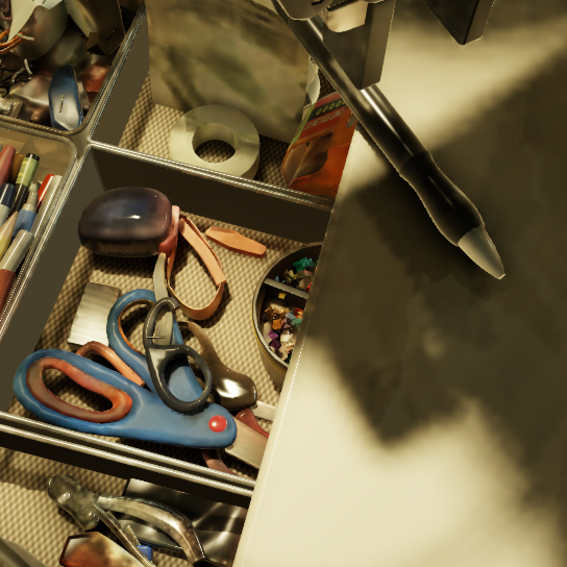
The z-distance from the camera to the spot at pixel (336, 52) is 0.25 m.
The image puts the spot at pixel (98, 241) at a depth of 0.47 m.
Of the spot at pixel (486, 168) and the spot at pixel (112, 81), the one in front from the camera's view is the spot at pixel (486, 168).
The distance between the lens and the dark rounded gadget at pixel (99, 224) is 0.47 m.
The z-distance from the camera to the spot at pixel (168, 256) is 0.49 m.
Looking through the camera, the spot at pixel (356, 182) is about 0.29 m away.
